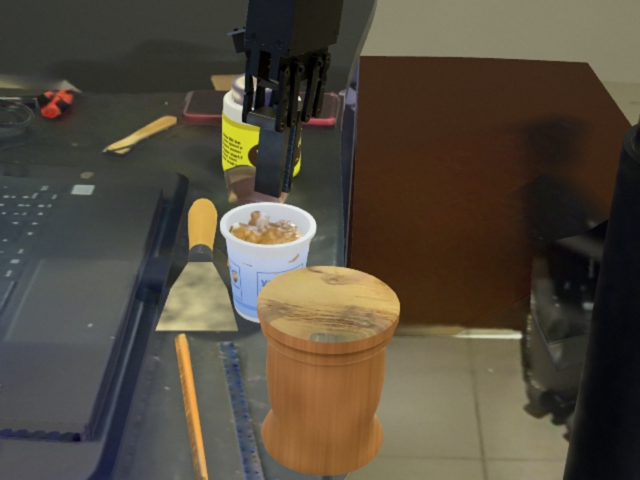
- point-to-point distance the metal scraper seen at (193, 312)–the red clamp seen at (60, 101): 17 inches
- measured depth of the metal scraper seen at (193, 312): 37 inches
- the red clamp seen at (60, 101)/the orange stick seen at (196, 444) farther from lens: the red clamp
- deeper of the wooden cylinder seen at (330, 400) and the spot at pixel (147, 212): the spot at pixel (147, 212)
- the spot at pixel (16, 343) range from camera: 33 inches
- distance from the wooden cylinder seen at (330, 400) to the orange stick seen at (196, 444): 4 inches
